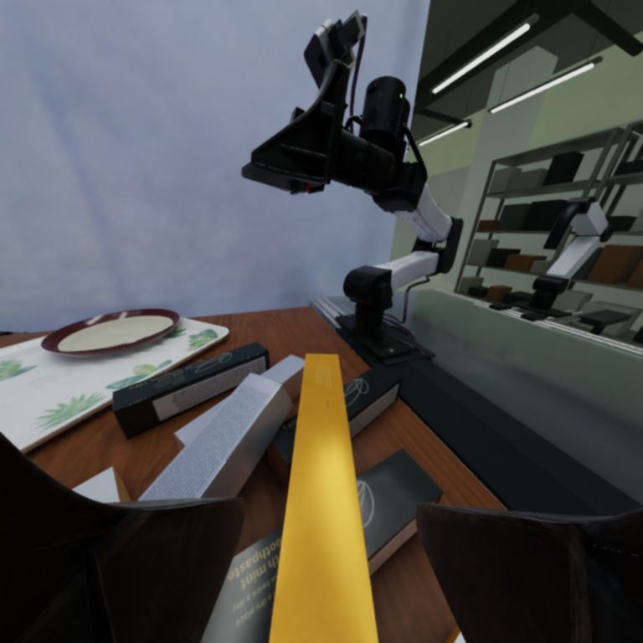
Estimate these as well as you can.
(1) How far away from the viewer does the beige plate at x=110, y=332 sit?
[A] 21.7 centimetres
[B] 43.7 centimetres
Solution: [B]
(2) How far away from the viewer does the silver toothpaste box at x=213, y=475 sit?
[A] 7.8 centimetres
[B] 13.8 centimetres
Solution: [B]
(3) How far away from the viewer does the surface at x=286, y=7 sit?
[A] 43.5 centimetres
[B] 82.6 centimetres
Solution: [A]
